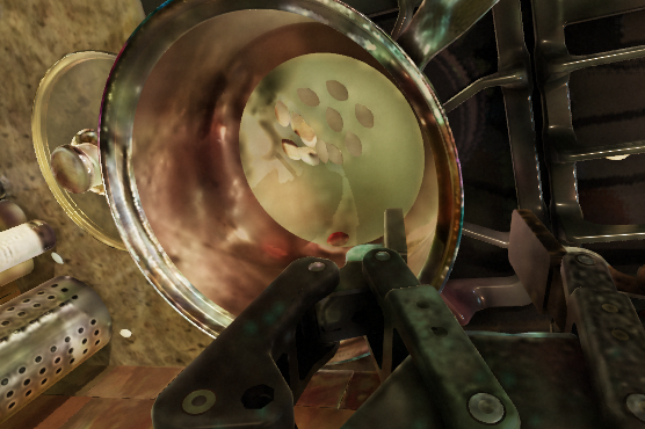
Quick one: lateral offset from the jaws to the silver saucepan seen at (179, 181) in metres? Left by 0.150 m
Quick one: lateral offset from the jaws to the spot at pixel (347, 117) in metres? Left by 0.050 m
Quick one: lateral offset from the jaws to the grate seen at (595, 0) in metres? Right by 0.090 m
Quick one: lateral offset from the jaws to the spot at pixel (517, 13) in metres? Right by 0.051 m
